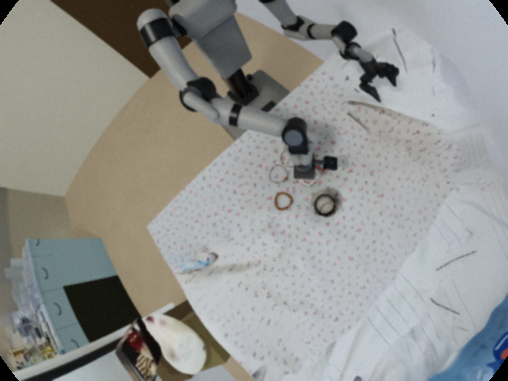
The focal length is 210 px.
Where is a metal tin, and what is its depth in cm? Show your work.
Location: (336, 200)
Endpoints: (310, 203), (339, 203)
Size in pixels = 339 - 310 = 29 px
True size ≈ 10.7 cm
Depth = focal length * true size / size in pixels = 210 * 10.7 / 29 = 77.5 cm
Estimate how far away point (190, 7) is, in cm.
42.2
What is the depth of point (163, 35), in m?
0.393
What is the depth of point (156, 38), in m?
0.390
